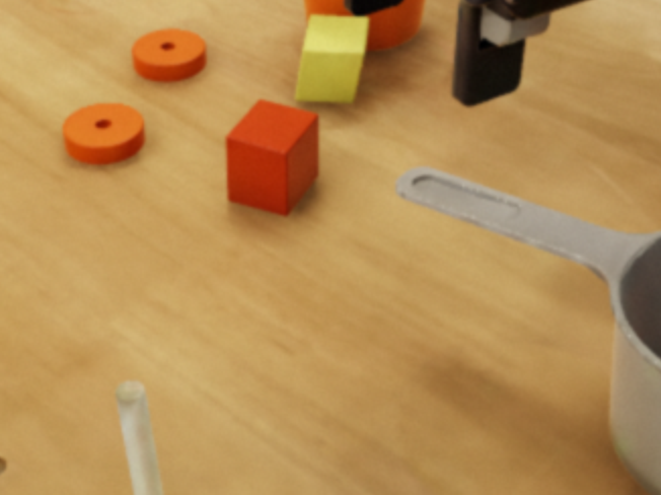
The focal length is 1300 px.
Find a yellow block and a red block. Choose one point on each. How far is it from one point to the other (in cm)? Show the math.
Yellow block: at (323, 76), depth ~ 60.1 cm
Red block: at (286, 132), depth ~ 53.1 cm
Gap across the image ~ 3.2 cm
Depth gap = 60.1 - 53.1 = 7.0 cm
Distance = sqrt(gap across the image**2 + depth gap**2) = sqrt(3.2**2 + 7.0**2) = 7.7 cm
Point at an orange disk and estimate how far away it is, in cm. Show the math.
Pixel: (112, 145)
Edges: (63, 133), (145, 133)
Apparent span = 145 - 63 = 82 px
Actual span ~ 3.7 cm
Depth = focal length * actual span / apparent span = 1300 * 3.7 / 82 = 58.7 cm
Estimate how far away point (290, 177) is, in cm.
52.9
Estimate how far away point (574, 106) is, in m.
0.597
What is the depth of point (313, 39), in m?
0.603
